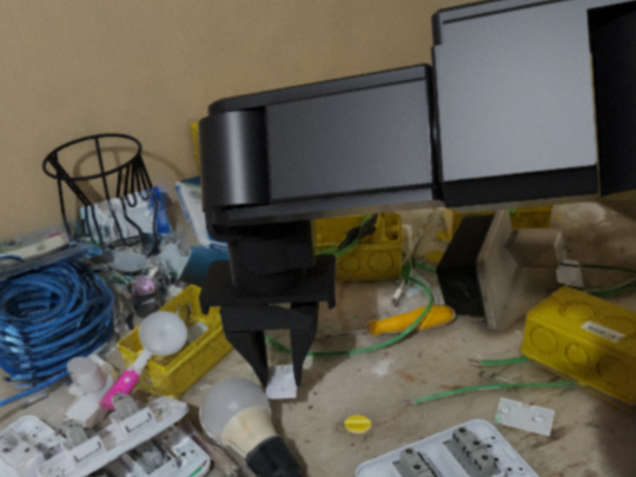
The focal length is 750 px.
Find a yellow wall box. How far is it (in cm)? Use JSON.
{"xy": [555, 325], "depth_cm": 61.5}
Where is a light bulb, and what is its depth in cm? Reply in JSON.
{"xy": [227, 422], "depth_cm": 57.7}
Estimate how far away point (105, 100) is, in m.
0.849
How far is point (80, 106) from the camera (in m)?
0.839
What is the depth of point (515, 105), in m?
0.377
